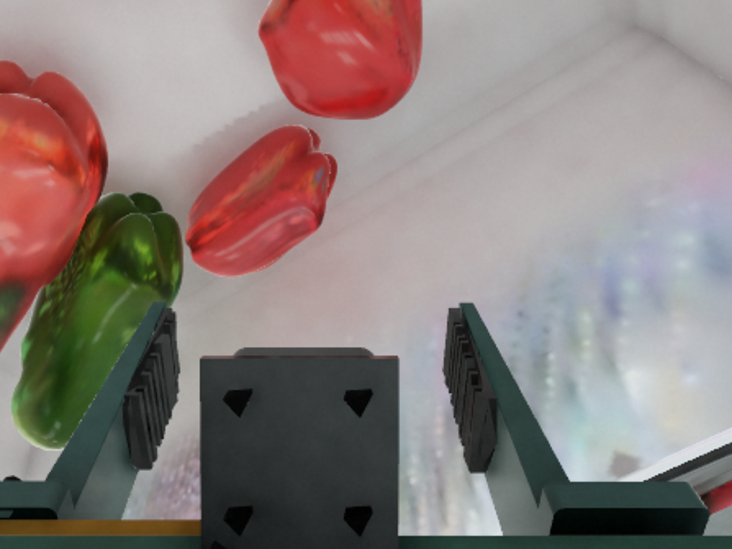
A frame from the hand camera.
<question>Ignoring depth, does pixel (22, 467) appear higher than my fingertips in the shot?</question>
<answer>nope</answer>
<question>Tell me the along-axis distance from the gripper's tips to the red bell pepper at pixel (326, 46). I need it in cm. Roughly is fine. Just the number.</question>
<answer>11</answer>
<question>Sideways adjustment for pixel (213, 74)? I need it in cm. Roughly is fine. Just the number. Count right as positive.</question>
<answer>-5</answer>
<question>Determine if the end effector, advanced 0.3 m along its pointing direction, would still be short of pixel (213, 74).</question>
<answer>nope</answer>
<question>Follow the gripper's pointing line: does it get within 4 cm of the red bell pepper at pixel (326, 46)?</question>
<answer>nope</answer>
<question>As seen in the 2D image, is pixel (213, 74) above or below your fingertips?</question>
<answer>above</answer>
